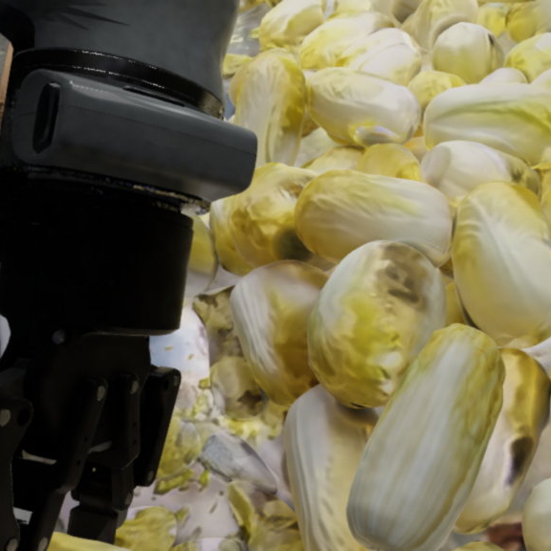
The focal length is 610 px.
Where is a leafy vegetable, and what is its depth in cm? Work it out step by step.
Pixel: (516, 229)
Edges: (481, 184), (528, 347)
Size in the image = √((528 − 481)² + (347 − 184)²) = 170 px
Physical size ≈ 13.4 cm
Distance = focal length × physical size ÷ size in the image = 610 × 13.4 ÷ 170 = 48.1 cm
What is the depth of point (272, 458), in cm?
44.6
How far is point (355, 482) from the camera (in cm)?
32.1
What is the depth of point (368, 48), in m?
0.804
